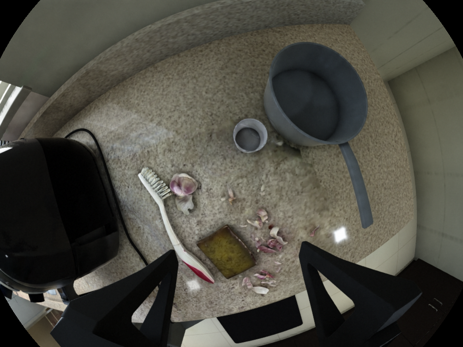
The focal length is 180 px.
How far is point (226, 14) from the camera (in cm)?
22.6
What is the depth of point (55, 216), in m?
0.156
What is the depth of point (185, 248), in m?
0.312
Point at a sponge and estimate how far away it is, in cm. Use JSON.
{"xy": [225, 239], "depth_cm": 29.2}
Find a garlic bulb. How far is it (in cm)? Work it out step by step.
Location: (185, 182)
Opposite edges: (178, 210), (185, 173)
Size in pixels = sqrt((185 - 178)^2 + (210 - 173)^2) = 38 px
Actual size: about 6.6 cm
Distance = focal length * actual size / size in pixels = 180 * 6.6 / 38 = 31.3 cm
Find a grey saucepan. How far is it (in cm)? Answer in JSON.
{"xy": [317, 114], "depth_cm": 29.7}
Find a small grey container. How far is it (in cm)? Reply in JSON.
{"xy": [246, 138], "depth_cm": 30.2}
